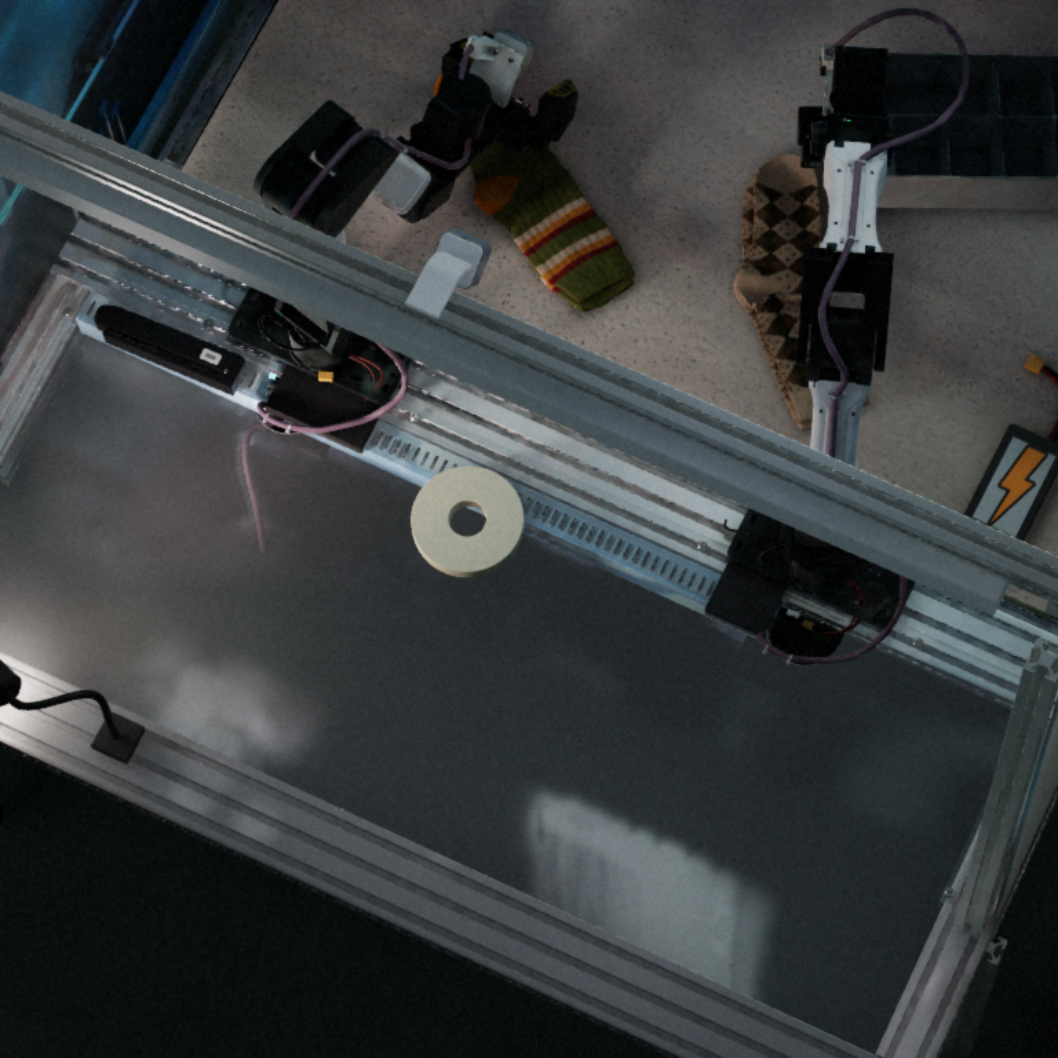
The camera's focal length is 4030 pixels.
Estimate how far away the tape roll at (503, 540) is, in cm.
438.4
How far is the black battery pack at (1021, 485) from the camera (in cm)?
439.6
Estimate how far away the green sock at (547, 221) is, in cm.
452.1
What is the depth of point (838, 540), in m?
3.410
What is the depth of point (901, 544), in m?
3.389
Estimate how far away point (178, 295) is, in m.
4.494
